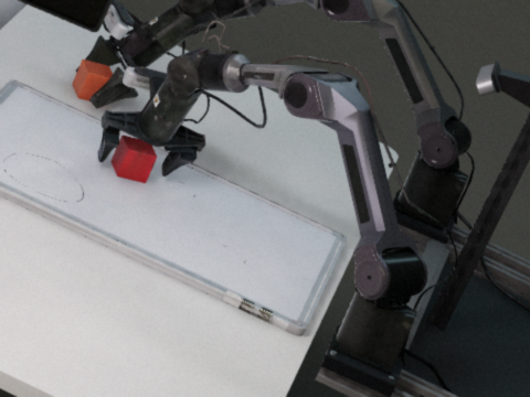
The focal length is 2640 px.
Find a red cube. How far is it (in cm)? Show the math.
Location: (133, 151)
Edges: (115, 151), (152, 167)
Span in the image = √((152 - 115)² + (167 - 151)²) = 40 px
True span ≈ 6.5 cm
Distance = focal length · true span / span in the image = 2640 · 6.5 / 40 = 429.0 cm
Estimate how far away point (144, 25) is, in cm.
434.4
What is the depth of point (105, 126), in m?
4.003
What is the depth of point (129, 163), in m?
4.070
